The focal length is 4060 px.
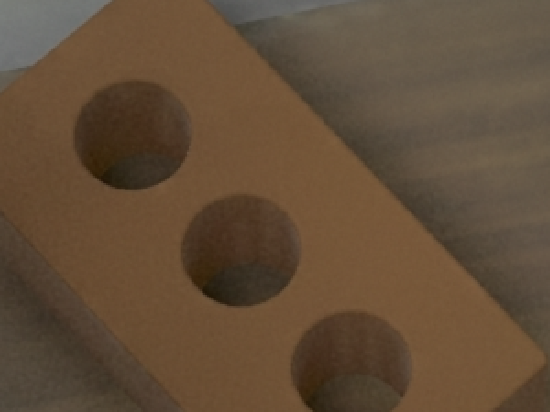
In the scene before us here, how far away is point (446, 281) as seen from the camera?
0.693 metres

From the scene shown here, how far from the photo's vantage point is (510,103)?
74.4 cm

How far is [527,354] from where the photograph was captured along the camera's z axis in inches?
27.08

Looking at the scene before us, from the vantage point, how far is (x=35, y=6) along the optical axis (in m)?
0.753

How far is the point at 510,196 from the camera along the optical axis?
0.738 m

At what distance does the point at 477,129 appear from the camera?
2.436 ft

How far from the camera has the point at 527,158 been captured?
740 mm

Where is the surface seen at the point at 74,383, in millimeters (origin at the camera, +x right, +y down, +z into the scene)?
(-36, 32, 729)

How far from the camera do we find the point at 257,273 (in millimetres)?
735

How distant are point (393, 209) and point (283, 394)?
1.49 inches

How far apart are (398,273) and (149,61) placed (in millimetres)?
58

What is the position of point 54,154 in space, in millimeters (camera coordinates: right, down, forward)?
(-38, -9, 702)

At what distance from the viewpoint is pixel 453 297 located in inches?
27.23

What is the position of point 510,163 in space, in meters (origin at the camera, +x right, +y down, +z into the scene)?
(0.043, -0.008, 0.740)
